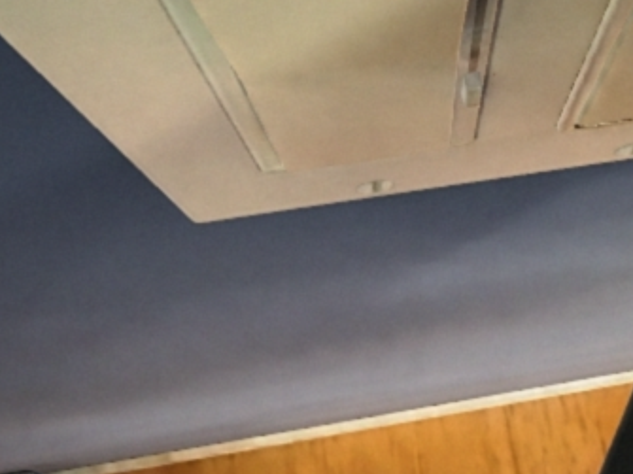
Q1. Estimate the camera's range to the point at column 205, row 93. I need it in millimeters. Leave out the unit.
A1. 97

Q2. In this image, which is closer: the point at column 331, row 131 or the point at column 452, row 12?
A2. point at column 452, row 12

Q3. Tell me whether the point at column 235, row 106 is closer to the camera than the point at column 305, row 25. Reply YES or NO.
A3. NO

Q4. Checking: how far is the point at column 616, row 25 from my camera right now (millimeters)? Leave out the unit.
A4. 88

